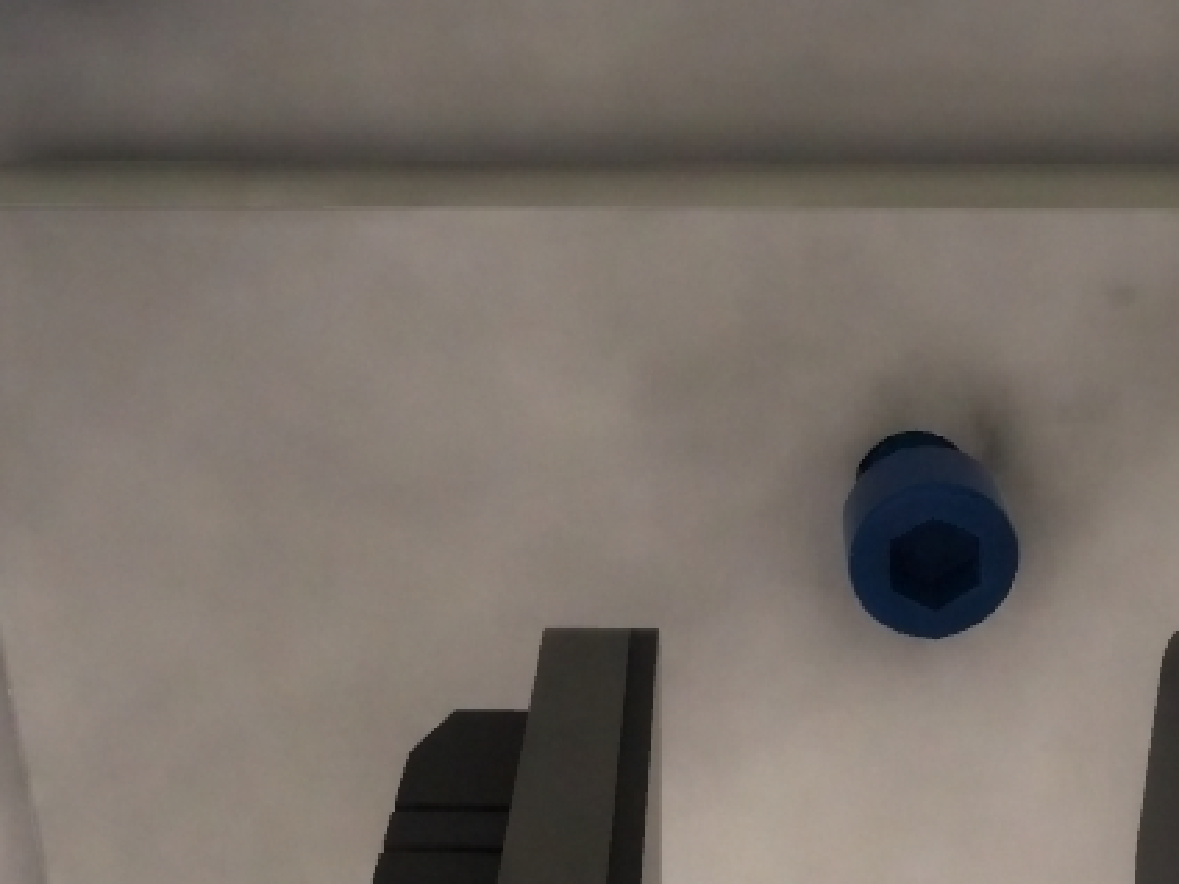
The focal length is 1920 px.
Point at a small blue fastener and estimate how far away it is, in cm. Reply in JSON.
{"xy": [899, 529], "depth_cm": 13.7}
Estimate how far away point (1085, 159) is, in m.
0.151
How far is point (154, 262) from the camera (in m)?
0.143
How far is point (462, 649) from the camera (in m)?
0.158
